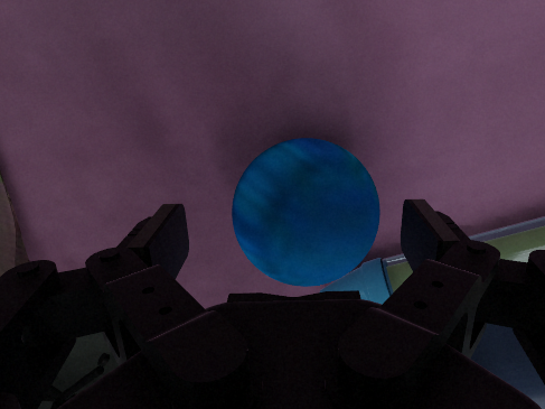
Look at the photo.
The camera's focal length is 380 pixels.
### Depth reading at the blue ball near (299, 194) (inches)?
5.4

### Looking from the camera, how much further away is pixel (403, 224) than pixel (154, 281) (inches)?
2.3

### what depth is pixel (409, 235) at
Use inches.
5.4

### pixel (313, 154) or pixel (55, 277) nearer to camera
pixel (55, 277)

